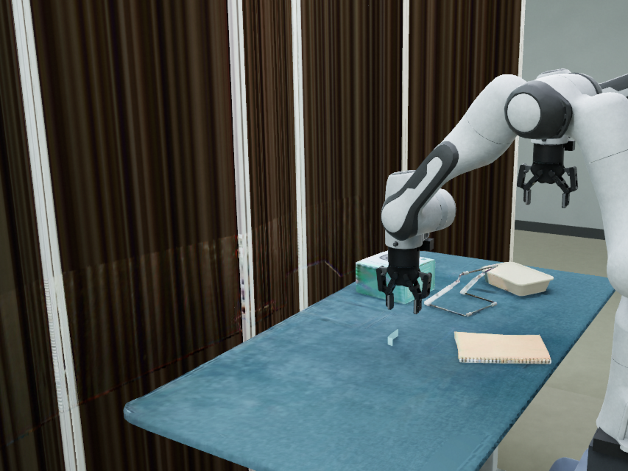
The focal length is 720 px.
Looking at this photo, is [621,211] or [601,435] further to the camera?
[601,435]

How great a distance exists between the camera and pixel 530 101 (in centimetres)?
124.7

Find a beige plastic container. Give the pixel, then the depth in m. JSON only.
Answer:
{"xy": [489, 278], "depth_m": 2.211}

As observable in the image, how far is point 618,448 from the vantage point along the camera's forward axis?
128.0 centimetres

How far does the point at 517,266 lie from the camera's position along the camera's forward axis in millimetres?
2258

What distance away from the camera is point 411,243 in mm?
1675

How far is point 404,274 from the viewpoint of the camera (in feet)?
5.654

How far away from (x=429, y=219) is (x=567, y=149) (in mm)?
513

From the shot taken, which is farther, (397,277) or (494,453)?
(494,453)

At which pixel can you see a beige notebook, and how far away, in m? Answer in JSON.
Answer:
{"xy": [523, 352], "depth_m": 1.711}

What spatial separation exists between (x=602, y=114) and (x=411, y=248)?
57.9 cm

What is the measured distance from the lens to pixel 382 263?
2147 mm

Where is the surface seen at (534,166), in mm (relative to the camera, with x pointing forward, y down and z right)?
(1820, -174, 561)

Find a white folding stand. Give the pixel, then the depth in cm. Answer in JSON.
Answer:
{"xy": [442, 292], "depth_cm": 200.9}

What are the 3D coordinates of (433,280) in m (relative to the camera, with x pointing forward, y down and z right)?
(2.181, 0.137, 0.363)

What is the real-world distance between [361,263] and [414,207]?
25.86 inches

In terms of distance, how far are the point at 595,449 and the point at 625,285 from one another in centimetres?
33.4

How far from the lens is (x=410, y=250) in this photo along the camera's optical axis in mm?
1686

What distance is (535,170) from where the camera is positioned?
1821 millimetres

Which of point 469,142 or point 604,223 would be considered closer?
point 604,223
